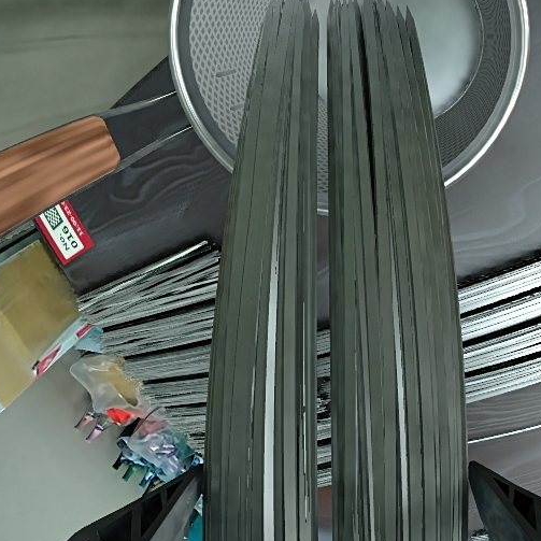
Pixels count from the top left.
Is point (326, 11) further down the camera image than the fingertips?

No.

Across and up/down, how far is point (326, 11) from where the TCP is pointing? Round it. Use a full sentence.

For a straight-on approach to point (326, 11), shift the end effector 1 centimetre left and 19 centimetres up.

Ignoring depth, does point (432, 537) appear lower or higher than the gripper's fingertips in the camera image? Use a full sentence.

Point (432, 537) is lower in the camera image.

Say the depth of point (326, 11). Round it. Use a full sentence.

Point (326, 11) is at a depth of 30 centimetres.

